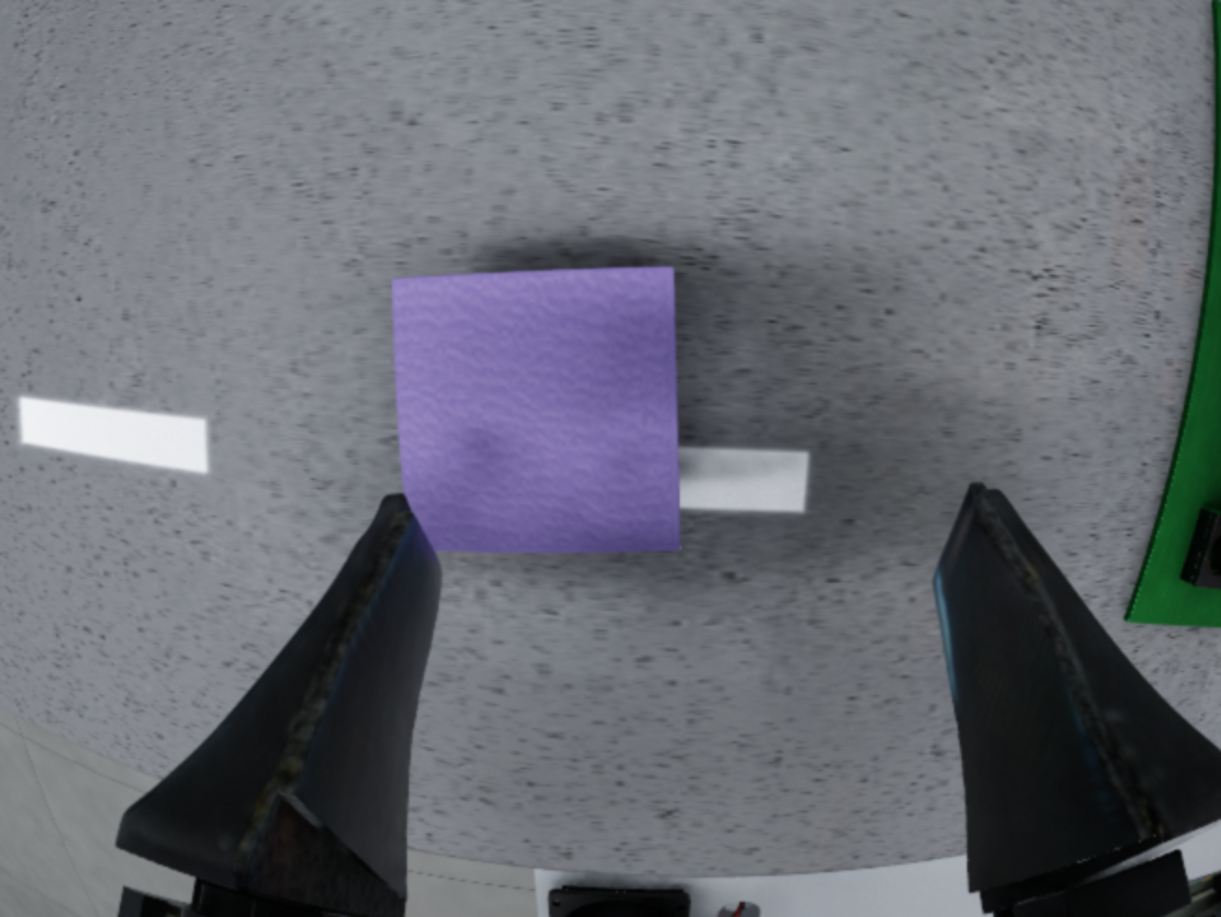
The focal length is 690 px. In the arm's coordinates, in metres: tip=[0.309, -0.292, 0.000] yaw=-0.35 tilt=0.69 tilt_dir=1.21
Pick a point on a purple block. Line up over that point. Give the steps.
Purple block: at (546, 413)
Spot straight below the gripper: (674, 437)
Gap right in the picture: about -0.029 m
Gap up in the picture: about 0.014 m
Picture right, in the arm's axes = (cos(yaw), sin(yaw)) = (cos(-0.35), sin(-0.35)) = (0.939, -0.343)
Picture up, in the arm's axes = (-sin(yaw), cos(yaw)) = (0.343, 0.939)
Move = gap right * picture right + gap up * picture up = -0.029 * (0.939, -0.343) + 0.014 * (0.343, 0.939) = (-0.022, 0.023) m
Target = tip + move = (0.309, -0.292) + (-0.022, 0.023) = (0.287, -0.269) m
Length of the move = sqrt((-0.022)^2 + 0.023^2) = 0.032 m
Lined up already (within 0.02 m)? 0.032 >= 0.02, so no
